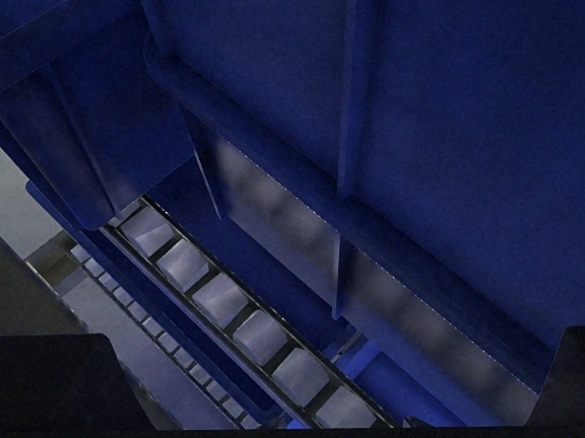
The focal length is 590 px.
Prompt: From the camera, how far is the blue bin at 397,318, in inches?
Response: It's 12.0 inches away.

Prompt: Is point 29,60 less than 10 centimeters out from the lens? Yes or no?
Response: No

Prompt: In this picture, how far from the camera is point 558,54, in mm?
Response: Maybe 120 millimeters.

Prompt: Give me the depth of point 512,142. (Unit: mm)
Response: About 149 millimeters.

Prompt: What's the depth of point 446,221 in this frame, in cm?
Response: It's 20.1 centimeters away.

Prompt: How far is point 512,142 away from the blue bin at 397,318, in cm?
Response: 17.2 centimeters or so.

